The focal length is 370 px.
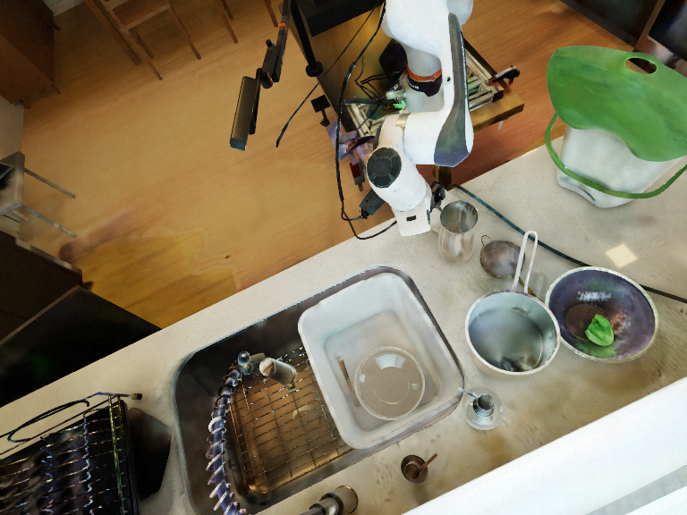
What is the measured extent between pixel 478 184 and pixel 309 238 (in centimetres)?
127.8

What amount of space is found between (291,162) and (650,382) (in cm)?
214.0

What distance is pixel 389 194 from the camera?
68.9 centimetres

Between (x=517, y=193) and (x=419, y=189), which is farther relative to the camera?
(x=517, y=193)

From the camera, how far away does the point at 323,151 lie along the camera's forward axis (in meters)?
2.428

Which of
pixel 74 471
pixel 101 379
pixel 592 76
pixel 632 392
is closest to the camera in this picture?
pixel 592 76

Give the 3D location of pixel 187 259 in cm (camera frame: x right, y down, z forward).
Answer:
(-95.4, 1.4, 228.7)

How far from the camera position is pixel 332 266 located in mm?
1006

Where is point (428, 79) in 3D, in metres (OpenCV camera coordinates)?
(0.273, -0.571, 1.198)

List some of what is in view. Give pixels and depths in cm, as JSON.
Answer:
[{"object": "lidded bin", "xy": [629, 121], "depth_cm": 63.0}, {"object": "steel pot", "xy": [501, 320], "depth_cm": 84.4}, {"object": "dish rack", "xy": [125, 451], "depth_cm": 83.7}, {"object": "tall steel cup", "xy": [454, 231], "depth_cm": 94.7}, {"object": "small mesh strainer", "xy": [504, 257], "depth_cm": 86.4}]

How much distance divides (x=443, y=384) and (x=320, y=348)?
1.182 feet

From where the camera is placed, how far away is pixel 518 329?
827 millimetres

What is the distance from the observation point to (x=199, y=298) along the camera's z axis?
2.146m

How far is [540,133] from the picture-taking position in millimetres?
2125

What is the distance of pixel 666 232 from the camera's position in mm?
855

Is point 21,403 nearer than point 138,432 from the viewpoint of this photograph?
No

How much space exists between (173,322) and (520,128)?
7.467 feet

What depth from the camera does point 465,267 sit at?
3.031ft
